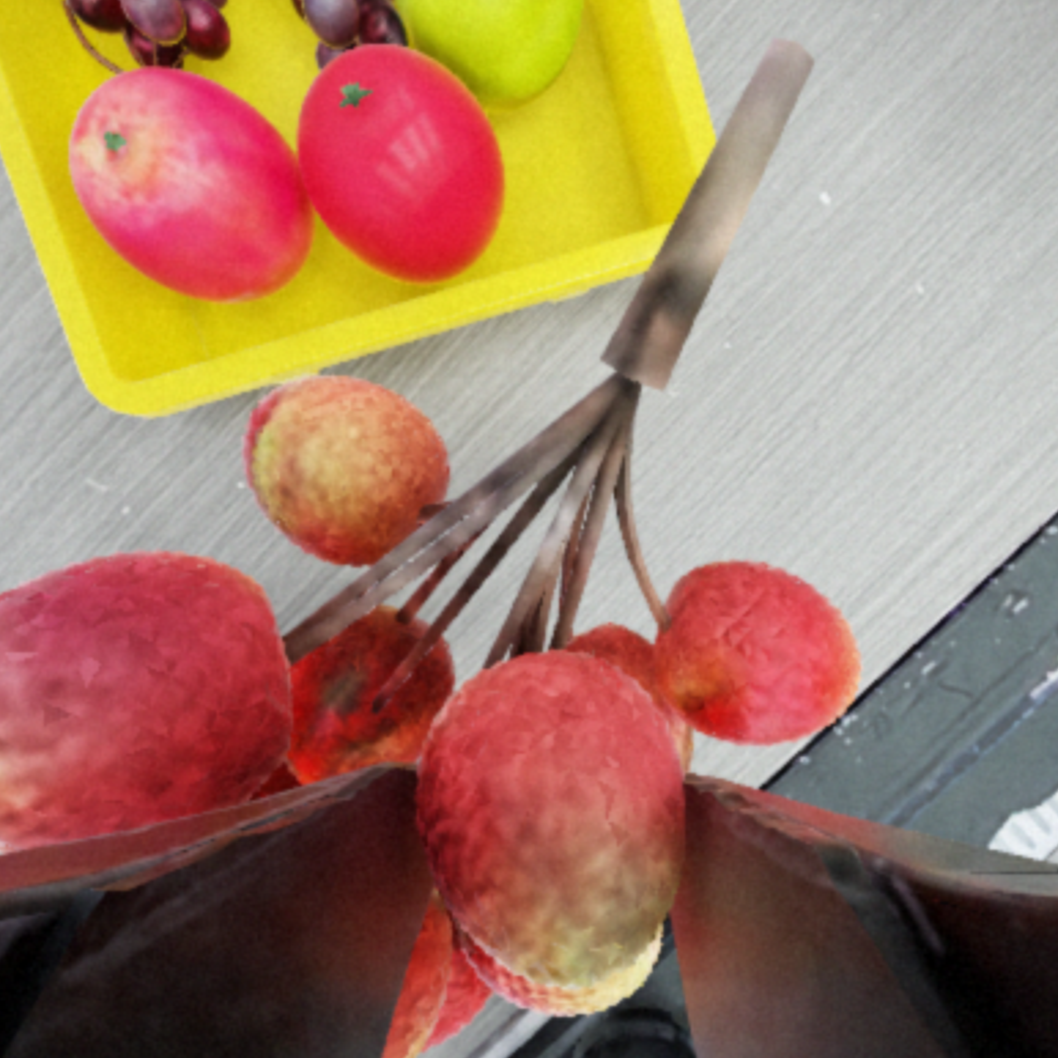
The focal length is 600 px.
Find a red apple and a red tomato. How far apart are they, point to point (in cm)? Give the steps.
Red apple: pixel (187, 146), depth ≈ 20.4 cm
Red tomato: pixel (409, 198), depth ≈ 21.4 cm
Offset in the image plane ≈ 7.3 cm
Depth offset = 21.4 - 20.4 = 1.0 cm
Straight-line distance = sqrt(offset in the image plane^2 + depth offset^2) = sqrt(7.3^2 + 1.0^2) = 7.4 cm
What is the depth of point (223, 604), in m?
0.08
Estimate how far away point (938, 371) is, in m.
0.29
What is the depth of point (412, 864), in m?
0.08
